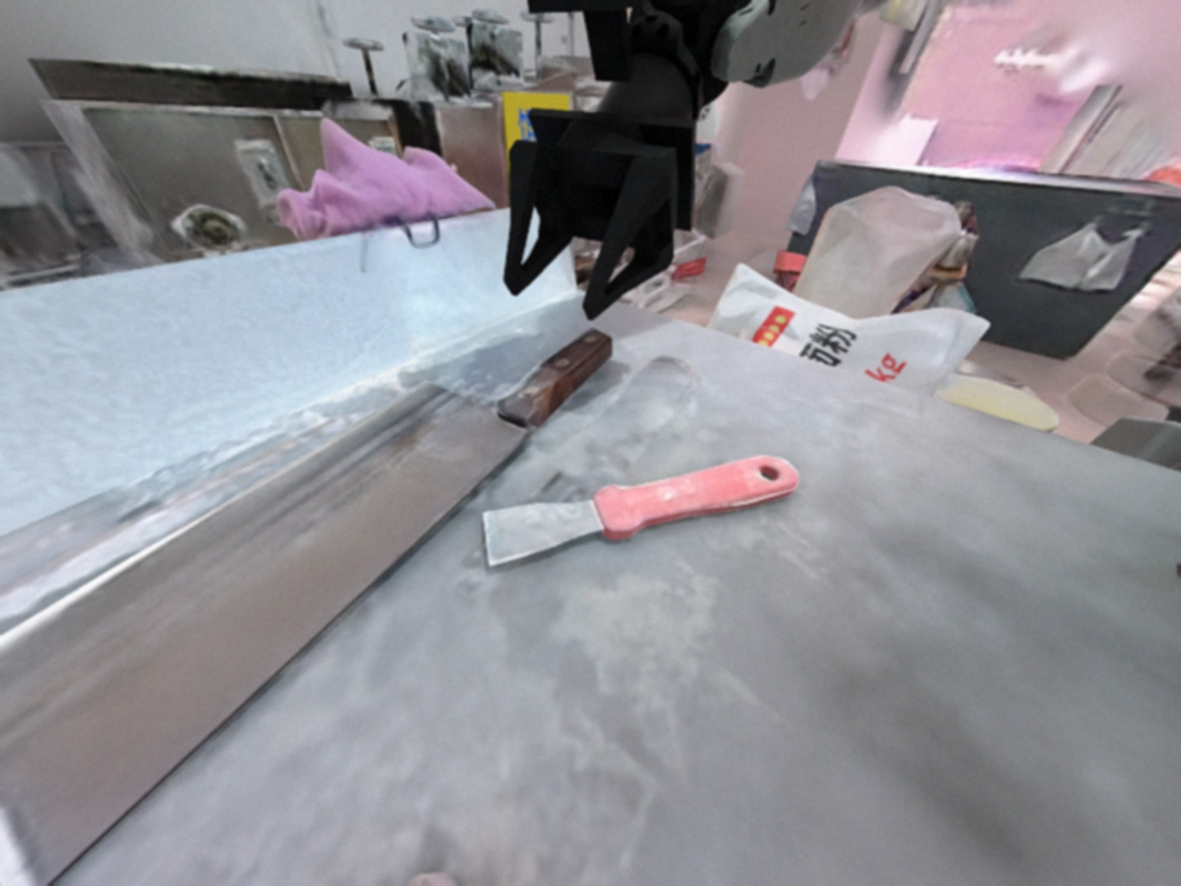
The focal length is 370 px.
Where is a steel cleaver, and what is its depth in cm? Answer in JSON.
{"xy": [79, 700], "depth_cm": 12.0}
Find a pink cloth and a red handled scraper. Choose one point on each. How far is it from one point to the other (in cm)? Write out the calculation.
Pink cloth: at (352, 176), depth ≈ 24.7 cm
Red handled scraper: at (711, 491), depth ≈ 19.9 cm
Difference in the image plane ≈ 29.8 cm
Depth difference = 24.7 - 19.9 = 4.8 cm
Distance = √(difference in the image plane² + depth difference²) = √(29.8² + 4.8²) = 30.2 cm
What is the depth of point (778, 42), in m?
0.26
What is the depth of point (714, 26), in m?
0.23
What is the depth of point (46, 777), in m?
0.11
